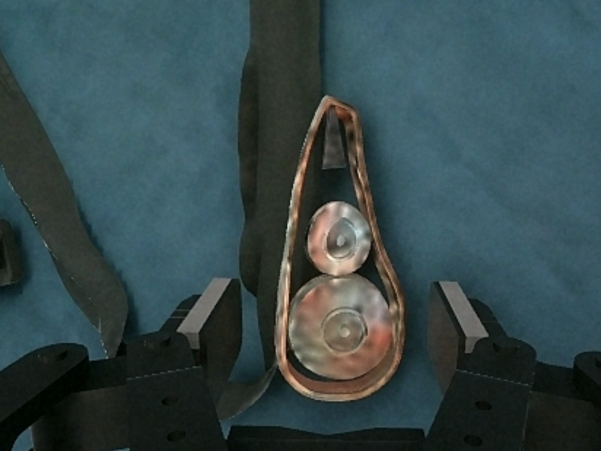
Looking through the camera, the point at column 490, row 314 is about 13.5 centimetres away.
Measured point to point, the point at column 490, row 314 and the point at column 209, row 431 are 8.5 centimetres apart.
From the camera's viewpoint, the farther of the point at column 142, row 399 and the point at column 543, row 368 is the point at column 543, row 368.
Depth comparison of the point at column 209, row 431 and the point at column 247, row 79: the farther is the point at column 247, row 79.
